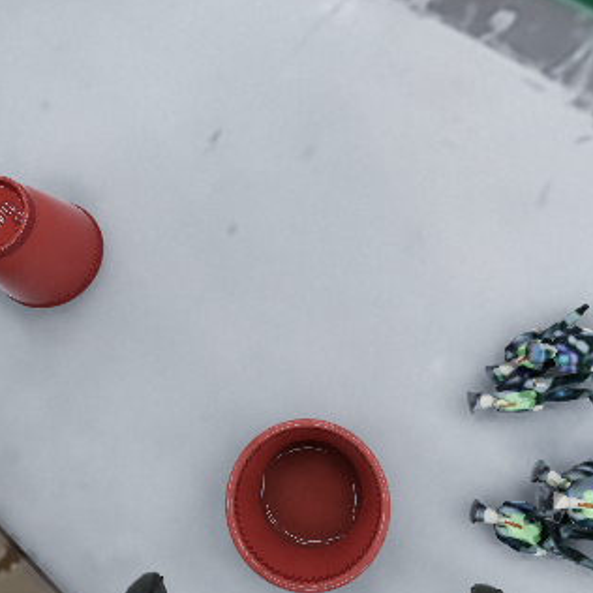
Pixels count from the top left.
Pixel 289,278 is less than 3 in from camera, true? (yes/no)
no

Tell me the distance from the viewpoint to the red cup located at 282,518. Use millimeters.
Its depth is about 129 mm.

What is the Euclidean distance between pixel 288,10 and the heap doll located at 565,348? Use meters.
roughly 0.15 m

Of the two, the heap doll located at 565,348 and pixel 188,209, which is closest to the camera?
It looks like the heap doll located at 565,348 is nearer.

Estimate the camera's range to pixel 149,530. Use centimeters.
Its depth is about 14 cm.

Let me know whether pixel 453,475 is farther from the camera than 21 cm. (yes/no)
no

